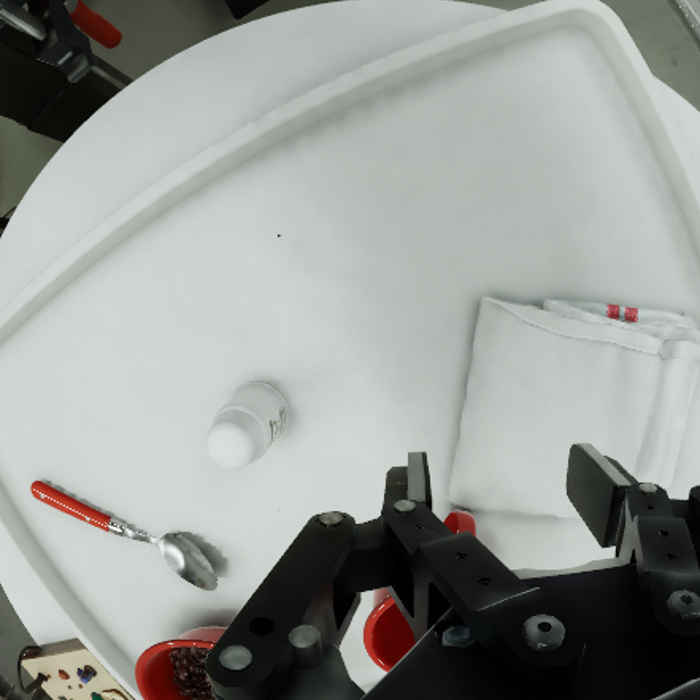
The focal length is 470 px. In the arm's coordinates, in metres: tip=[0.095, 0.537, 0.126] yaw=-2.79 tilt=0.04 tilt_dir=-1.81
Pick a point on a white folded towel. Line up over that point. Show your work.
White folded towel: pixel (524, 351)
Going straight down, the gripper lands at: (447, 382)
Offset right in the picture ≈ 0.050 m
Offset up in the picture ≈ 0.021 m
Picture right, in the arm's axes = (cos(yaw), sin(yaw)) = (cos(-2.79), sin(-2.79)) = (-0.939, -0.344)
Picture up, in the arm's axes = (-sin(yaw), cos(yaw)) = (0.344, -0.939)
Move = offset right × picture right + offset up × picture up = 0.050 × (-0.939, -0.344) + 0.021 × (0.344, -0.939) = (-0.040, -0.037) m
Target = tip + move = (0.095, 0.537) + (-0.040, -0.037) = (0.055, 0.500) m
Distance to move = √((-0.040)² + (-0.037)²) = 0.054 m
Lined up to begin with (within 0.02 m)? 0.054 ≥ 0.02, so no
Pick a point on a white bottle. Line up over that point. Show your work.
White bottle: pixel (245, 416)
Going straight down, the gripper lands at: (447, 382)
Offset right in the picture ≈ -0.119 m
Offset up in the picture ≈ -0.003 m
Picture right, in the arm's axes = (cos(yaw), sin(yaw)) = (cos(-2.79), sin(-2.79)) = (-0.939, -0.344)
Picture up, in the arm's axes = (-sin(yaw), cos(yaw)) = (0.344, -0.939)
Move = offset right × picture right + offset up × picture up = -0.119 × (-0.939, -0.344) + (-0.003) × (0.344, -0.939) = (0.111, 0.044) m
Target = tip + move = (0.095, 0.537) + (0.111, 0.044) = (0.206, 0.581) m
Distance to move = √(0.111² + 0.044²) = 0.119 m
Lined up to begin with (within 0.02 m)? 0.119 ≥ 0.02, so no
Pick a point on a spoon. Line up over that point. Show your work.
Spoon: pixel (173, 554)
Going straight down, the gripper lands at: (447, 382)
Offset right in the picture ≈ -0.219 m
Offset up in the picture ≈ -0.137 m
Picture right, in the arm's axes = (cos(yaw), sin(yaw)) = (cos(-2.79), sin(-2.79)) = (-0.939, -0.344)
Picture up, in the arm's axes = (-sin(yaw), cos(yaw)) = (0.344, -0.939)
Move = offset right × picture right + offset up × picture up = -0.219 × (-0.939, -0.344) + (-0.137) × (0.344, -0.939) = (0.159, 0.204) m
Target = tip + move = (0.095, 0.537) + (0.159, 0.204) = (0.254, 0.741) m
Distance to move = √(0.159² + 0.204²) = 0.259 m
Lined up to begin with (within 0.02 m)? 0.259 ≥ 0.02, so no
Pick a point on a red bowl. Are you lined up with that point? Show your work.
Red bowl: pixel (148, 672)
Going straight down, the gripper lands at: (447, 382)
Offset right in the picture ≈ -0.255 m
Offset up in the picture ≈ -0.238 m
Picture right, in the arm's axes = (cos(yaw), sin(yaw)) = (cos(-2.79), sin(-2.79)) = (-0.939, -0.344)
Picture up, in the arm's axes = (-sin(yaw), cos(yaw)) = (0.344, -0.939)
Move = offset right × picture right + offset up × picture up = -0.255 × (-0.939, -0.344) + (-0.238) × (0.344, -0.939) = (0.158, 0.311) m
Target = tip + move = (0.095, 0.537) + (0.158, 0.311) = (0.253, 0.848) m
Distance to move = √(0.158² + 0.311²) = 0.349 m
Lined up (within 0.02 m)? 0.349 ≥ 0.02, so no
